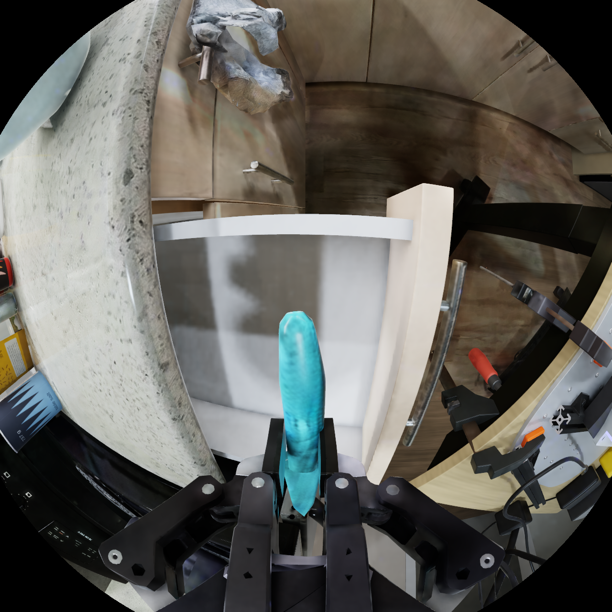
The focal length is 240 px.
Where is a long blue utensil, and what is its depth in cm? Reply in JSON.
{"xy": [301, 398], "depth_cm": 9.5}
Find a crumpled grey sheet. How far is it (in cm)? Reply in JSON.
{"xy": [231, 77], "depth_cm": 17.5}
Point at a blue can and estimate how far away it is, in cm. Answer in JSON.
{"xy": [51, 403], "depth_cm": 22.1}
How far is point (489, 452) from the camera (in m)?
0.170
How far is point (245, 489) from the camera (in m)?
0.069
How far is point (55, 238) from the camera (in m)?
0.112
